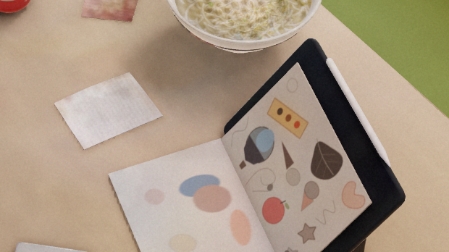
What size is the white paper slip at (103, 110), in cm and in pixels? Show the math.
Physical size ≈ 10.9 cm
Opposite edges: (68, 126), (146, 93)
Size in pixels = √((146 - 68)² + (126 - 93)²) = 85 px
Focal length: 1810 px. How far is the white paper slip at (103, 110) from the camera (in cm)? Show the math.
Distance from the camera = focal length × physical size / size in pixels = 1810 × 10.9 / 85 = 232.1 cm
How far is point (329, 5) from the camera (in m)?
2.753
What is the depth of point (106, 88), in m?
2.279
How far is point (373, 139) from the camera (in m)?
2.080
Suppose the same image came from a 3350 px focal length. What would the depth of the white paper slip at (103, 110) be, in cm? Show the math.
Distance from the camera = focal length × physical size / size in pixels = 3350 × 10.9 / 85 = 429.6 cm
